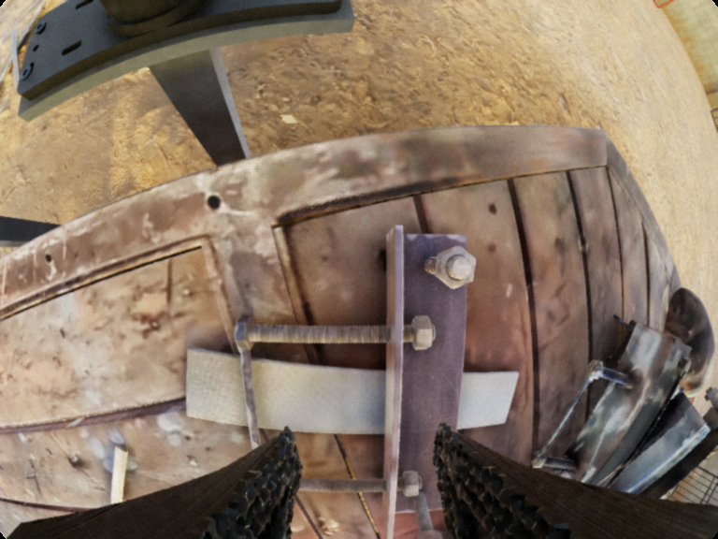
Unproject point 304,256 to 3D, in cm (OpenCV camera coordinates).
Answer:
(-2.5, -0.6, 14.1)

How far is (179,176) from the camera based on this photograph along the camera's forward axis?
729 millimetres

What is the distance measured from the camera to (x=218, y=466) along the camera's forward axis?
5.15 inches

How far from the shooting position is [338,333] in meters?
0.12

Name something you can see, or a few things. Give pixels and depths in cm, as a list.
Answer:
- metal angle bracket (437,351): 14.2 cm

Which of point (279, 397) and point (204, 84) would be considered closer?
point (279, 397)

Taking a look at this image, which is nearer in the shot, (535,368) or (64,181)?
(535,368)

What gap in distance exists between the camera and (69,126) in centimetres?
60.5

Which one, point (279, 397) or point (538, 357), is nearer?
point (279, 397)

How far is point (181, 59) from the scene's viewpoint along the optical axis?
0.14m

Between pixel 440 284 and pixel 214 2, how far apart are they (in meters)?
0.18

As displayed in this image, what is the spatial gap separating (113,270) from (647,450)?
39.8 centimetres

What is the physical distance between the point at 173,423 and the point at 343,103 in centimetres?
91.0

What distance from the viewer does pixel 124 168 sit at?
0.68m

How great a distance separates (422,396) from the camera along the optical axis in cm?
14.3

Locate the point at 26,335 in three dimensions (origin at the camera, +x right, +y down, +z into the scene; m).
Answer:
(-0.190, 0.038, 0.097)

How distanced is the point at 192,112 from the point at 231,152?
12.0cm

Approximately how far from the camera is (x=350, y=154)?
0.14 metres
